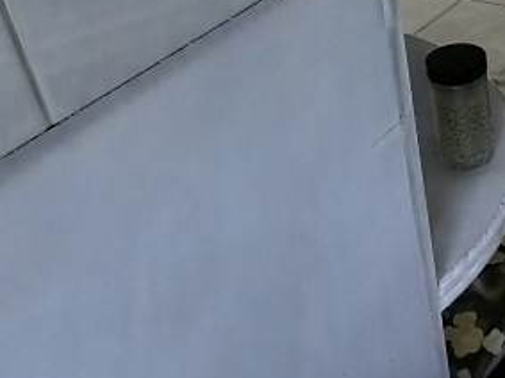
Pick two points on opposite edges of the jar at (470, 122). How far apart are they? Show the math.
Physical size ≈ 4.2 cm
Endpoints: (435, 128), (492, 120)
Size in pixels = √((492 - 435)² + (128 - 120)²) = 58 px
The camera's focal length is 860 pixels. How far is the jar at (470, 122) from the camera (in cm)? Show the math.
Distance = focal length × physical size / size in pixels = 860 × 4.2 / 58 = 62.3 cm
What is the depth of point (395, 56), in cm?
46.4
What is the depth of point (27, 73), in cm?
30.4
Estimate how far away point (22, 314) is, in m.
0.349
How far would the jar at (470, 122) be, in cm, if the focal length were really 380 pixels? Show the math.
Distance = focal length × physical size / size in pixels = 380 × 4.2 / 58 = 27.5 cm
